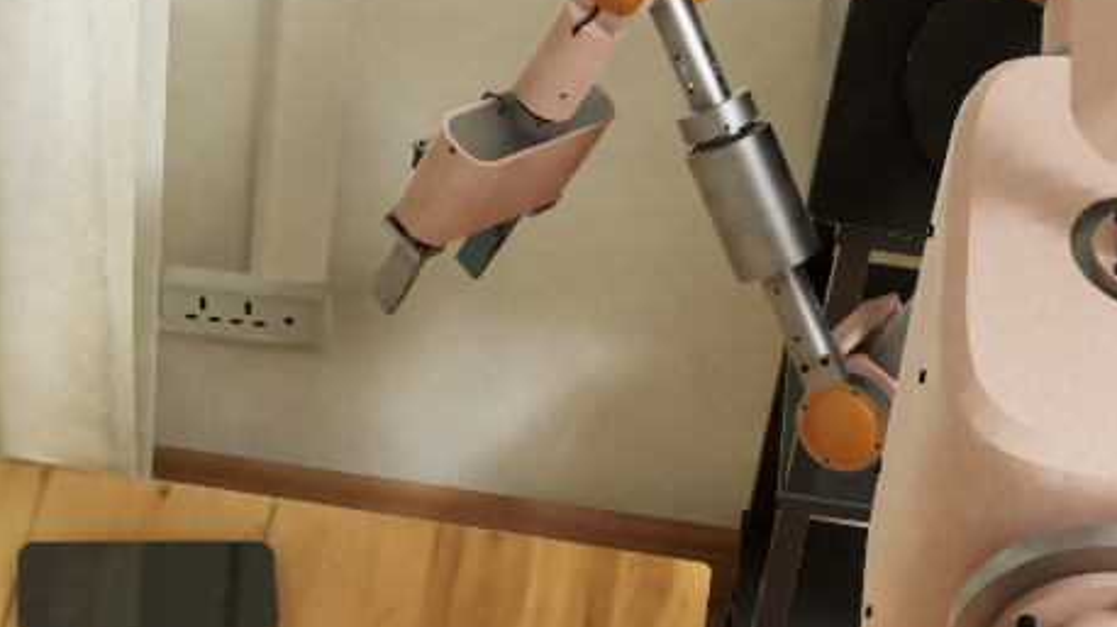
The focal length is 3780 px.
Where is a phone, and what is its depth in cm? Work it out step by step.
Position in the image: (74, 601)
Endpoints: (17, 590), (277, 590)
Apparent size = 277 - 17 = 260 px
Actual size ~ 16.7 cm
Depth = focal length * actual size / apparent size = 3780 * 16.7 / 260 = 242.8 cm
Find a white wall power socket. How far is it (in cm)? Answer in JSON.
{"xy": [208, 306], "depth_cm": 306.5}
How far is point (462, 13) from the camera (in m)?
2.854
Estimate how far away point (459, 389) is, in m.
3.138
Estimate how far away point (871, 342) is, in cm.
248.3
